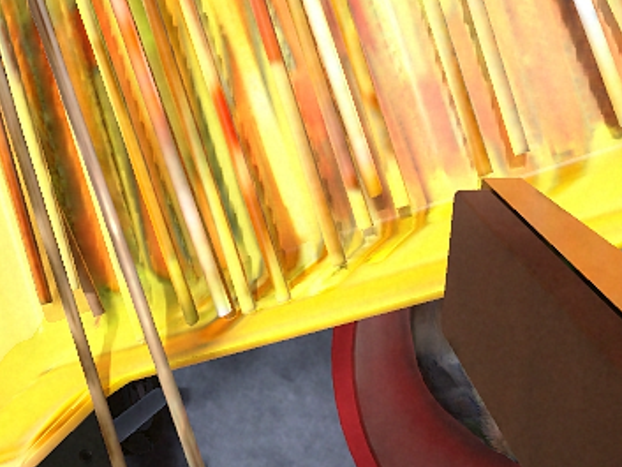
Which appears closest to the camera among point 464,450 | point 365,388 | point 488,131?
point 488,131

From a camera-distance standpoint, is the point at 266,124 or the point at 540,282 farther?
the point at 266,124

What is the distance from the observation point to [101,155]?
0.662ft

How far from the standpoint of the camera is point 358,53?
17.7 centimetres

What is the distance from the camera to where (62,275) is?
176mm

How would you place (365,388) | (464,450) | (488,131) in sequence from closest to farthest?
(488,131)
(365,388)
(464,450)

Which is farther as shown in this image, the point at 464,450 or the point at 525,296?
the point at 464,450

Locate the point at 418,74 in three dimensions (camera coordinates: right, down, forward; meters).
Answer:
(0.022, -0.033, 0.189)

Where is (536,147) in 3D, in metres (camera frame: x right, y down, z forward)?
(0.046, -0.018, 0.186)

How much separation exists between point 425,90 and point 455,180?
0.02 metres

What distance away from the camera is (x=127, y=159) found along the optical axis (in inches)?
7.90

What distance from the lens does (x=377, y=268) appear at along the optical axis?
0.599 feet

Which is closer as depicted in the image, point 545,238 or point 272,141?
point 545,238

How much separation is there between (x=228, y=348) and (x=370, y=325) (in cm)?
52.0

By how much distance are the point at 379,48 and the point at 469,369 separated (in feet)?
0.40

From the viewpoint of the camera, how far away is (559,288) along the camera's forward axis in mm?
63

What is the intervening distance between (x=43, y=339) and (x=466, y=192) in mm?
148

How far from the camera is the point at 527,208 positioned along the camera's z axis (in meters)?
0.08

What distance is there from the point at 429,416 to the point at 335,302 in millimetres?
661

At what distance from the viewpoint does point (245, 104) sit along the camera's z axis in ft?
0.64

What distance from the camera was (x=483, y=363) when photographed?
77mm

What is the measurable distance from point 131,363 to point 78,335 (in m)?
0.01

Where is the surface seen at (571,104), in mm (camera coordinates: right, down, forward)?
(53, -26, 185)
